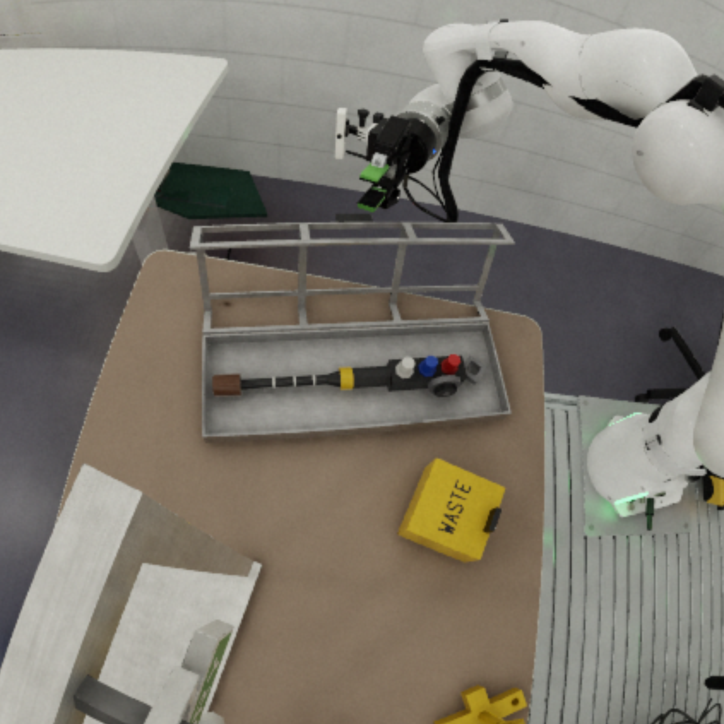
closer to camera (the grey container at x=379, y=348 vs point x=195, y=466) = Point x=195, y=466.
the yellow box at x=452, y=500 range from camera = 56.1 cm.
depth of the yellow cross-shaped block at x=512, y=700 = 50.9 cm.
